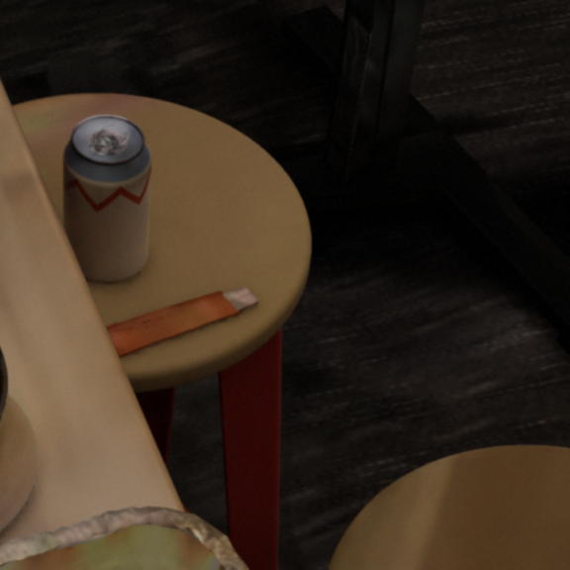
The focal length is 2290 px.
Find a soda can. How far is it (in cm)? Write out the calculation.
Pixel: (94, 233)
Edge pixels: (107, 114), (107, 282)
Size in the image = 282 - 114 = 168 px
Physical size: about 13.1 cm
Depth = focal length * physical size / size in the image = 2290 * 13.1 / 168 = 178.6 cm
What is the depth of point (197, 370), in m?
1.717
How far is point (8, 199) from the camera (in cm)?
139.5
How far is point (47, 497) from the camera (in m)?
1.233
